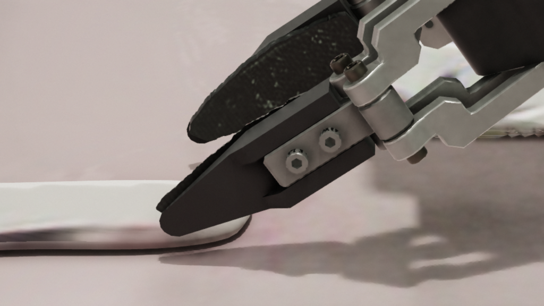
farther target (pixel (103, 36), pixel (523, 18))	Pixel (103, 36).
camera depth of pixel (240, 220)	20.1 inches.
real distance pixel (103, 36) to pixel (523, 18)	10.1 inches.
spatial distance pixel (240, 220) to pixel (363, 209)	1.4 inches.
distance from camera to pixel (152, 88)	24.5 inches.
